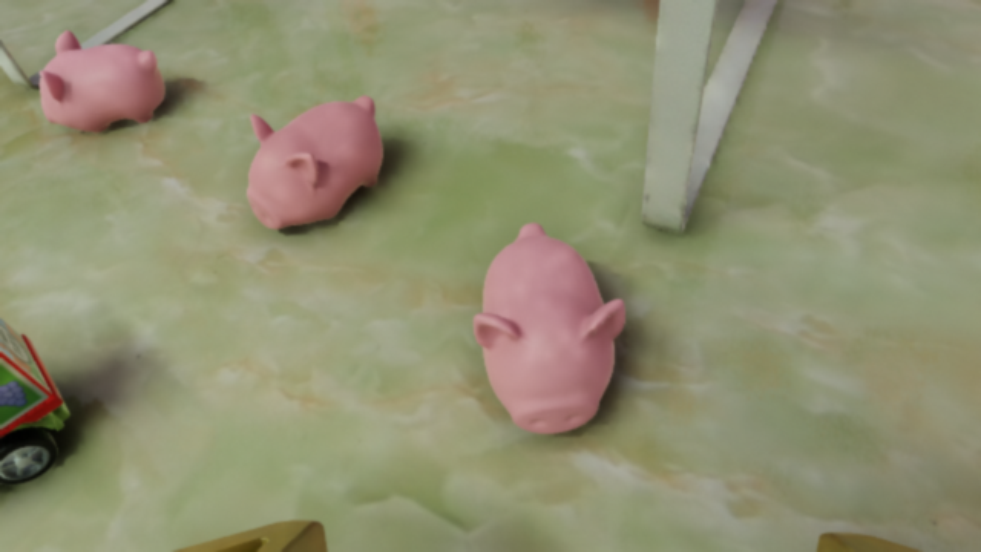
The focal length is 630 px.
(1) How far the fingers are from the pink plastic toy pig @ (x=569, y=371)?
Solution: 49 mm
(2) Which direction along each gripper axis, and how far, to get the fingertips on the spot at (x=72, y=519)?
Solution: left 111 mm, down 36 mm, forward 38 mm
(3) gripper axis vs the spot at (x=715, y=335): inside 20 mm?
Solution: no
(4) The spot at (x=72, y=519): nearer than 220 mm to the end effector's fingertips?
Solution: yes
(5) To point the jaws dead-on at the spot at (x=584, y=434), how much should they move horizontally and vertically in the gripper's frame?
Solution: right 7 mm, down 18 mm
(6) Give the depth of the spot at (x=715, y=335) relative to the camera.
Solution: 161 mm
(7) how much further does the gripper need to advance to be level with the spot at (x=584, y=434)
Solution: 55 mm
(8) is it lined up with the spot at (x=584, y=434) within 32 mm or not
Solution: yes
